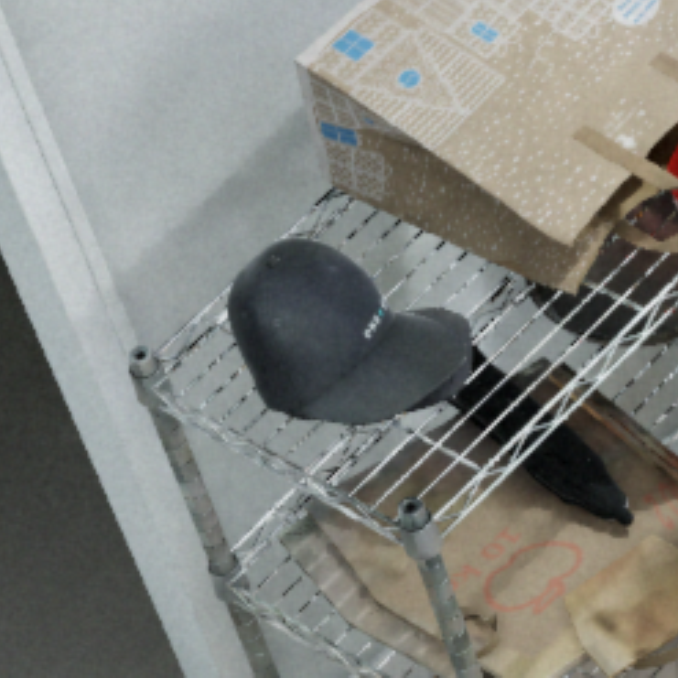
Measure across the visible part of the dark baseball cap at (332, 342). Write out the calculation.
True span ≈ 15.1 cm
Opposite edges: (283, 411), (375, 284)
Span in pixels = √((375 - 283)² + (411 - 284)²) = 157 px
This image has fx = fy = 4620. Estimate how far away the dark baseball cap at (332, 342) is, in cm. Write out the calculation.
Distance = focal length · true span / span in pixels = 4620 · 15.1 / 157 = 444.3 cm
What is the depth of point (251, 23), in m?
4.861
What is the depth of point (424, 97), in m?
4.542
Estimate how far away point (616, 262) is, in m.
4.950
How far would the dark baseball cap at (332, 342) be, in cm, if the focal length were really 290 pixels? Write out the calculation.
Distance = focal length · true span / span in pixels = 290 · 15.1 / 157 = 27.9 cm
